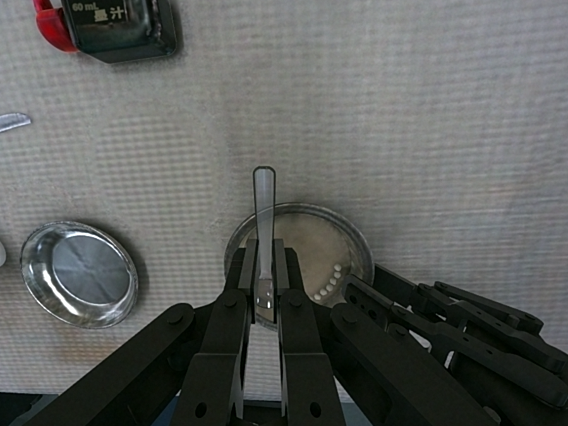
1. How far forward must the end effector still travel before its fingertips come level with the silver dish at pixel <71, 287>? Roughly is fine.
Around 9 centimetres forward.
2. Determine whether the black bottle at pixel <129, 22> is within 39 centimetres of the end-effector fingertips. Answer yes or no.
yes
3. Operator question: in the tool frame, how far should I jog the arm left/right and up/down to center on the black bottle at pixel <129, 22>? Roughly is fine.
The alignment correction needed for the black bottle at pixel <129, 22> in the gripper's frame is 10 centimetres to the left and 14 centimetres up.
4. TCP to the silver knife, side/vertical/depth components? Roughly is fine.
Move the gripper 26 centimetres to the left, 7 centimetres up and 12 centimetres forward.
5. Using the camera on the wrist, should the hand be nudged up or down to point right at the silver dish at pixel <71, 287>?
Down from the camera's view.
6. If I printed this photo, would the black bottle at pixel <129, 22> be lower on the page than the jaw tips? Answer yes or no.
No.
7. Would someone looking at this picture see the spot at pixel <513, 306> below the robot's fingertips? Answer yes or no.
Yes.
